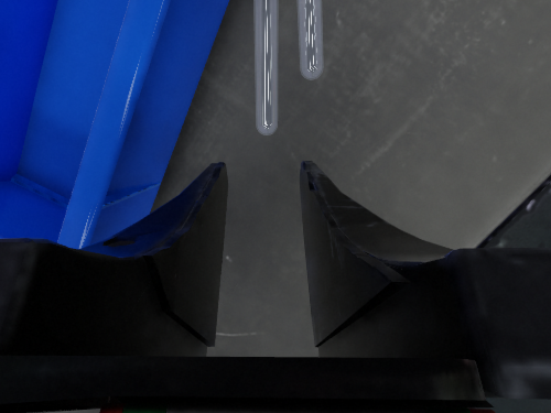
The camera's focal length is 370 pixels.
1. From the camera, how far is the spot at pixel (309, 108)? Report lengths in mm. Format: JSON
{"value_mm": 198}
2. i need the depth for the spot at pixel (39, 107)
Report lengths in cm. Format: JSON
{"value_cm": 20.3}
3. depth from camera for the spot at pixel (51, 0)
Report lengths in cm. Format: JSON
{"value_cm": 18.6}
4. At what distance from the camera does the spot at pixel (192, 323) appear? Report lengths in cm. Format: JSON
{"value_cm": 9.2}
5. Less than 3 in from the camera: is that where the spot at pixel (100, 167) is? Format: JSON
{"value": false}
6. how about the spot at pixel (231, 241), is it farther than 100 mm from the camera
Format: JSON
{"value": true}
